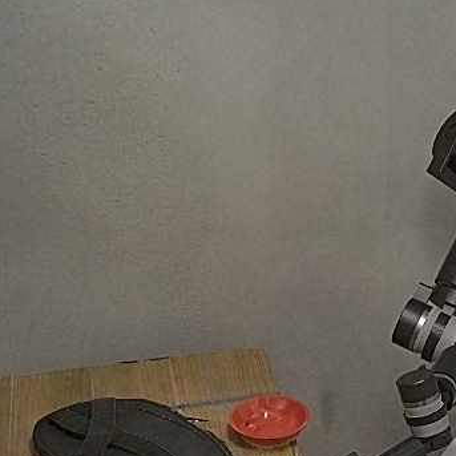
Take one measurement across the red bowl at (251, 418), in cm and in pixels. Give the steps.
True size ≈ 16.1 cm
Opposite edges: (228, 420), (308, 420)
Size in the image = 308 − 228 = 80 px
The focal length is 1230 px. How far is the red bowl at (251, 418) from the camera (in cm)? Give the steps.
Depth = focal length × true size ÷ size in the image = 1230 × 16.1 ÷ 80 = 247.5 cm
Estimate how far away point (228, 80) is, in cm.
252.0
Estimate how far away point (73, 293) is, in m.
2.697
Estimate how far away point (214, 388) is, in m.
2.689
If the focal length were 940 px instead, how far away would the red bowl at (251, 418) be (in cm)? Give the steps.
Depth = focal length × true size ÷ size in the image = 940 × 16.1 ÷ 80 = 189.2 cm
